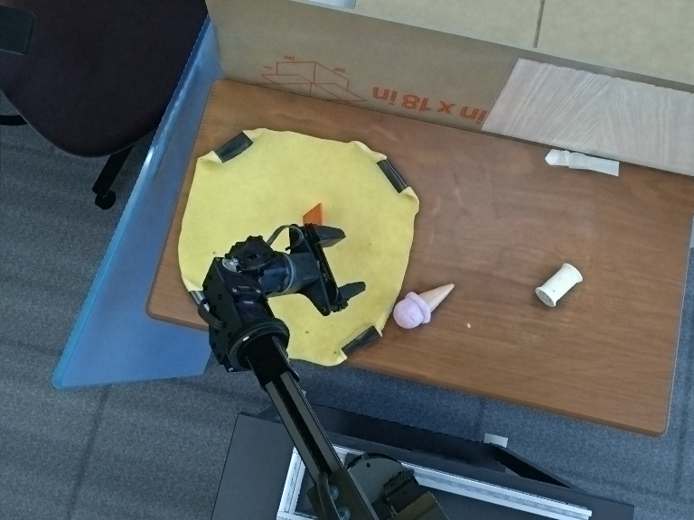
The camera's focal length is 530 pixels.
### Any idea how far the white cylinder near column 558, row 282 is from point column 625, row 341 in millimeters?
Just about 119 millimeters.

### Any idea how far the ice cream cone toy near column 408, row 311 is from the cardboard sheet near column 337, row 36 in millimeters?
Just about 330 millimeters.

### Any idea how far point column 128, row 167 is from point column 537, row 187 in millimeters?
Just about 1128 millimeters.

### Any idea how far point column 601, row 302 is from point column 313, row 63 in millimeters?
Just about 473 millimeters.

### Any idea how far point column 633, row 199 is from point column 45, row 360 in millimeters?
Just about 1348 millimeters.

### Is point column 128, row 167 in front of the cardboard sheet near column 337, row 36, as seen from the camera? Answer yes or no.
No.

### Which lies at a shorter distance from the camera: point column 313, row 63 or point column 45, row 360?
Point column 313, row 63, it seems.

